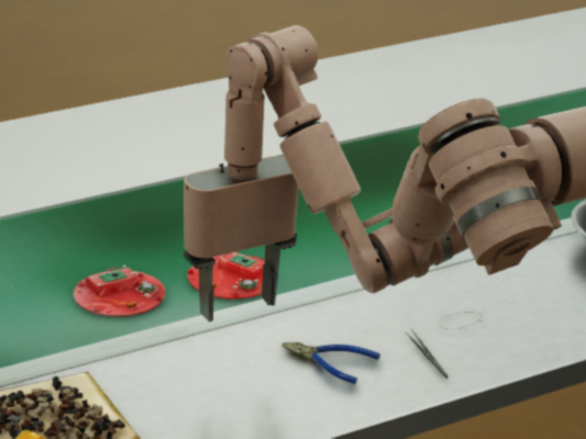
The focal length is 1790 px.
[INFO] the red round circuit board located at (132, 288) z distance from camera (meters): 2.50
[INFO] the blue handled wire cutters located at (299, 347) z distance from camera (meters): 2.36
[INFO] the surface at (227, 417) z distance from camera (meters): 2.22
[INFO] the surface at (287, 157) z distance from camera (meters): 2.14
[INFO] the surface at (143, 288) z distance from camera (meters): 2.49
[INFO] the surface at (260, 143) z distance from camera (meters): 2.17
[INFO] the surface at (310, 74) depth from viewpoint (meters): 2.18
